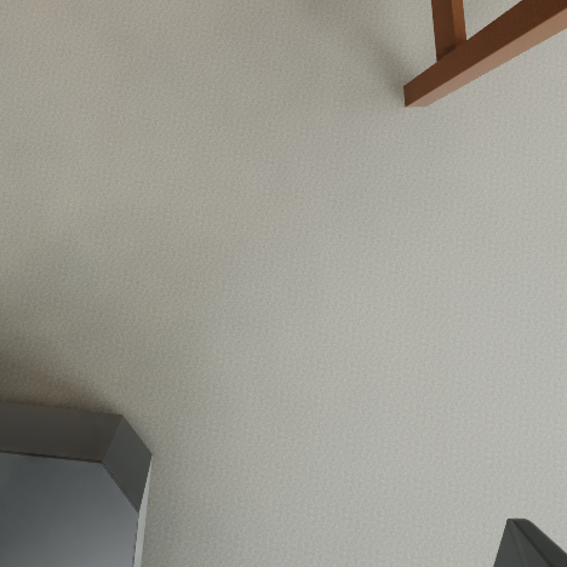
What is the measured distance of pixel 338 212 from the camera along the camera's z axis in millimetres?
1121

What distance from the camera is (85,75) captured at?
1020 mm

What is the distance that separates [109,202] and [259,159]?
0.311 metres

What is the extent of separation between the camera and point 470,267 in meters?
1.168

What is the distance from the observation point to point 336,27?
108.5 cm

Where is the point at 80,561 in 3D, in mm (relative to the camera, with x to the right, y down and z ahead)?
(-297, 381, 871)

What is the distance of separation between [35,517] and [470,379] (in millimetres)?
793

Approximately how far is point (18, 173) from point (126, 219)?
23.5 cm

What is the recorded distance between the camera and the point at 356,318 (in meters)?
1.144

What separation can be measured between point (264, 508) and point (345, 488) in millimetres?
153

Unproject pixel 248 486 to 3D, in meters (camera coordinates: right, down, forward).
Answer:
(-0.076, 0.355, 1.143)

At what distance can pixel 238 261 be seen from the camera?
1101mm

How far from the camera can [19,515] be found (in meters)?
0.853

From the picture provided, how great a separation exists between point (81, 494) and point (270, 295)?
0.463 metres

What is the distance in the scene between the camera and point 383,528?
1.186 m

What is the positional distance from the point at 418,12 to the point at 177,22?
0.502 m

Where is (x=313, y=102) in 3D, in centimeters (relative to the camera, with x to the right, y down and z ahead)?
(5.9, -36.8, 109.3)

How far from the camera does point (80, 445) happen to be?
0.906 meters
